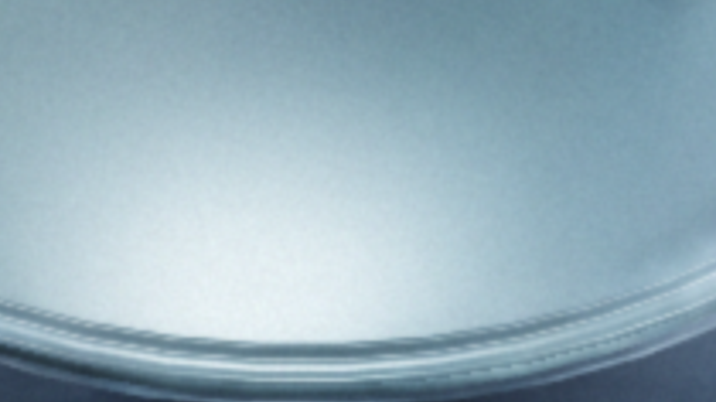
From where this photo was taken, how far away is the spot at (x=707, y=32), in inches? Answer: I'd estimate 20.8 inches.
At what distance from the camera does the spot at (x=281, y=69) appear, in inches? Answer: The spot at (x=281, y=69) sits about 20.5 inches away.
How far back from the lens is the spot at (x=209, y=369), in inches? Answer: Estimated at 19.6 inches.
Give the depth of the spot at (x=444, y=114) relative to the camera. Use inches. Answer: Looks like 20.4 inches.
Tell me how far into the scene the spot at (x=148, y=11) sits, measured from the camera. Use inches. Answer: That's 20.7 inches.
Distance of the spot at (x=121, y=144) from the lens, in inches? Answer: Roughly 20.3 inches from the viewpoint.
